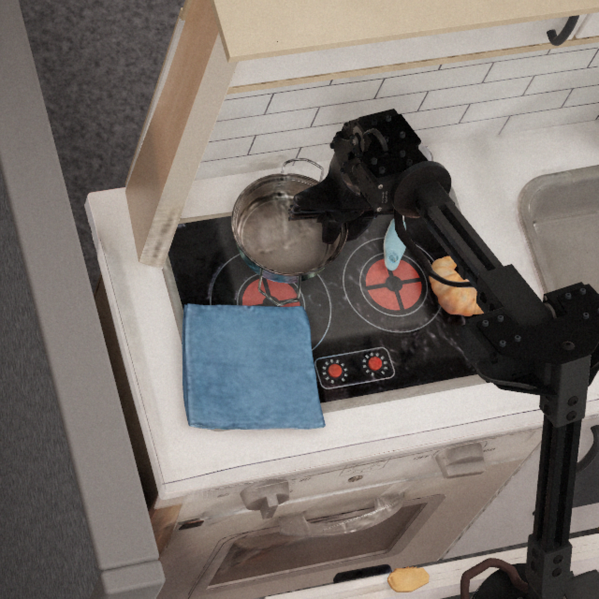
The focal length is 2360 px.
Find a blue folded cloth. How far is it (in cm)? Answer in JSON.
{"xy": [232, 377], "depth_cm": 199.2}
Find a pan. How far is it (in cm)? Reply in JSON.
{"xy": [278, 254], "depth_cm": 201.8}
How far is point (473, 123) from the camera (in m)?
2.118
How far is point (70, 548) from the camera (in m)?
1.730
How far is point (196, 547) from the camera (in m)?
2.141
